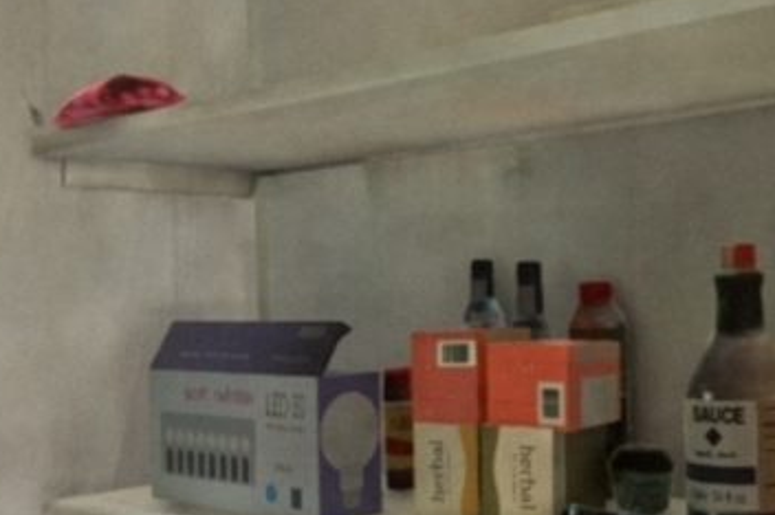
**Question:** How about the red box at x=588, y=386, does it exceed 13 cm across?
**Answer:** no

**Question:** Which is further into the scene, the bottle at x=738, y=458 or the tea box at x=445, y=480?
**Answer:** the tea box

